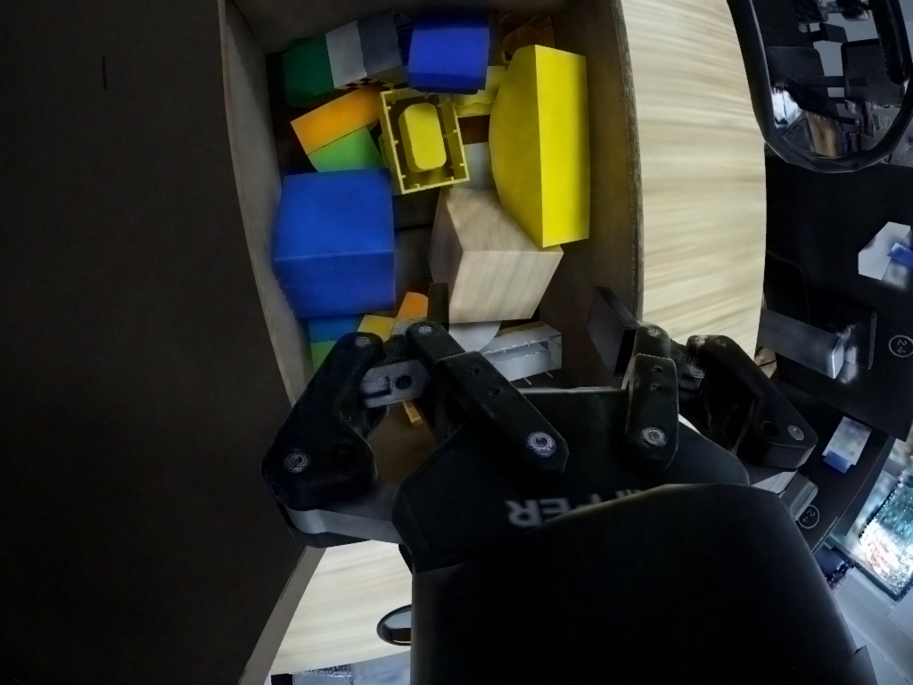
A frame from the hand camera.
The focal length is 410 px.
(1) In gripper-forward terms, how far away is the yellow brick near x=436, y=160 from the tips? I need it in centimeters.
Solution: approximately 3.0 cm
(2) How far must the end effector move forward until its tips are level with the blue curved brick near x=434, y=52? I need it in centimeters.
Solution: approximately 2.1 cm
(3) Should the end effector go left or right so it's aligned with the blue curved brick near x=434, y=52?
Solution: left
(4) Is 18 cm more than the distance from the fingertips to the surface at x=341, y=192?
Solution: yes
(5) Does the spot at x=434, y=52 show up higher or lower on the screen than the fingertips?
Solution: higher
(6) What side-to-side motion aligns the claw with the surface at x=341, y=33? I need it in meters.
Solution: left 0.080 m
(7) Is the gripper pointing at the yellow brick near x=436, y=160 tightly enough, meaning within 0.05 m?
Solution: no
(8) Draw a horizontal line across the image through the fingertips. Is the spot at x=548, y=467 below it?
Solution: yes
